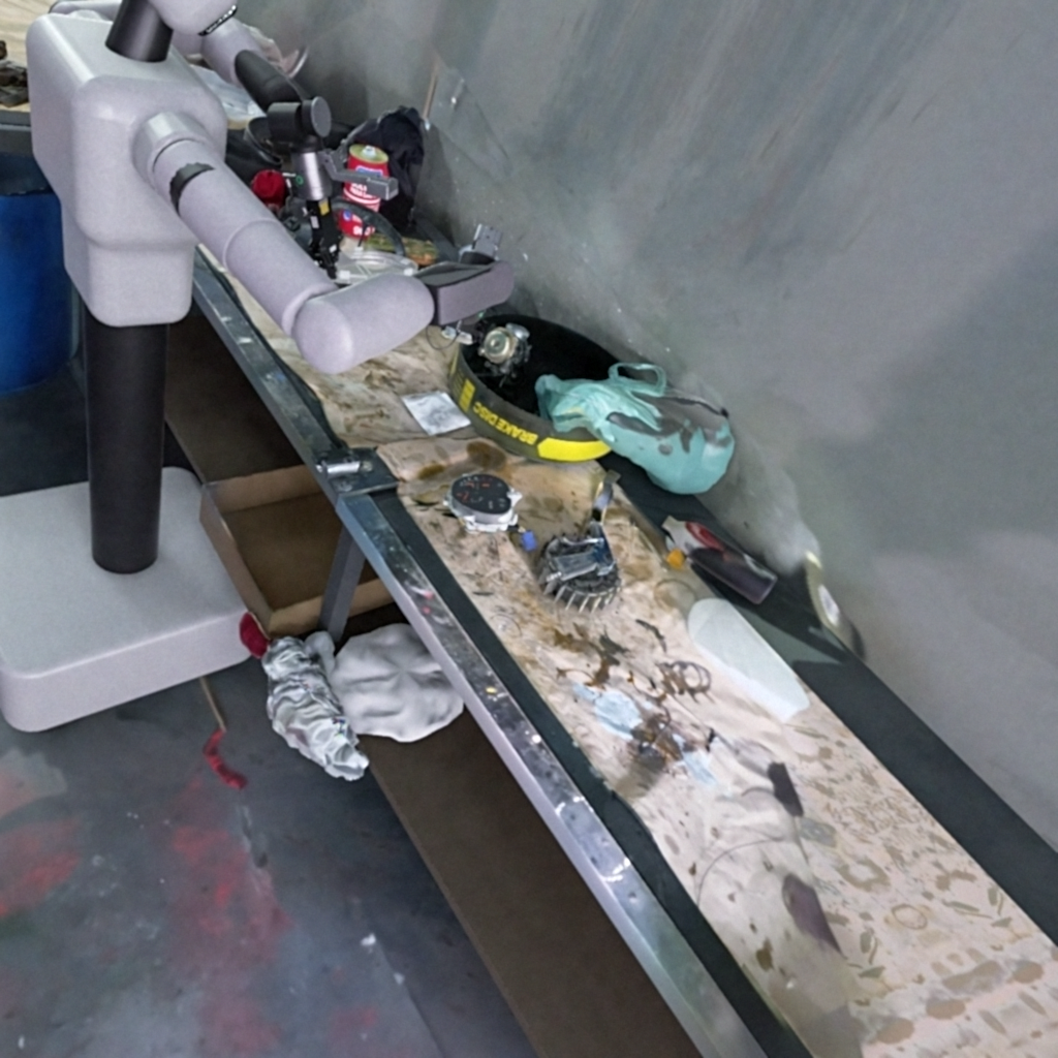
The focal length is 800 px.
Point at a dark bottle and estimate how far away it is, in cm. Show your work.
Position in the image: (752, 583)
Endpoints: (665, 521), (769, 591)
Size in the image = √((769 - 665)² + (591 - 521)²) = 125 px
Physical size ≈ 22.3 cm
Distance = focal length × physical size / size in the image = 800 × 22.3 / 125 = 142.7 cm
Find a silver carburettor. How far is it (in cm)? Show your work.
Position in the image: (507, 343)
Endpoints: (500, 388), (505, 328)
Size in the image = √((505 - 500)² + (388 - 328)²) = 60 px
Physical size ≈ 11.7 cm
Distance = focal length × physical size / size in the image = 800 × 11.7 / 60 = 156.0 cm
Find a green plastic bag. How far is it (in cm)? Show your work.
Position in the image: (683, 436)
Endpoints: (572, 379), (727, 463)
Size in the image = √((727 - 572)² + (463 - 379)²) = 176 px
Physical size ≈ 34.6 cm
Distance = focal length × physical size / size in the image = 800 × 34.6 / 176 = 157.3 cm
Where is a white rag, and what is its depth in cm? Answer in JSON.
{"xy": [401, 687], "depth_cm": 155.8}
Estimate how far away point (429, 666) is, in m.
1.614
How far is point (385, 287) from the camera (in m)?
0.976
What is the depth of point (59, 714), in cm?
160.8
